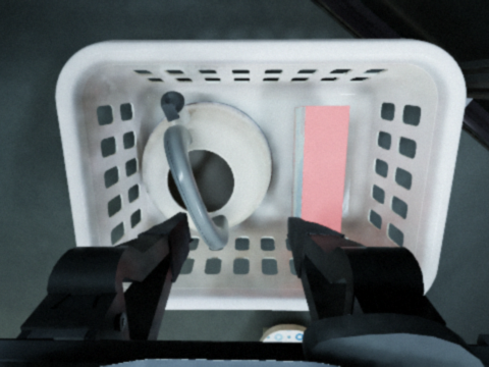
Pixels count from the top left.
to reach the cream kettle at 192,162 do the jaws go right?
No

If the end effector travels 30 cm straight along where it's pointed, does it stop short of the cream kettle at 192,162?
No

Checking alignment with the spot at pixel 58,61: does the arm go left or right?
The spot at pixel 58,61 lies to the gripper's left.

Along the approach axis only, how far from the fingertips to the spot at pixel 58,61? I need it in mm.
Looking down the gripper's axis, the fingertips are behind the spot at pixel 58,61 by 188 mm.

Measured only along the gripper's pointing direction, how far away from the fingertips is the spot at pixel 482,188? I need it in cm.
The fingertips would come level with the spot at pixel 482,188 after a forward move of 17.8 cm.

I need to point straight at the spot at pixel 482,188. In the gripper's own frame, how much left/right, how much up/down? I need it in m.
To line the gripper up with the spot at pixel 482,188 in its own frame, it should move 0.250 m right and 0.033 m down.

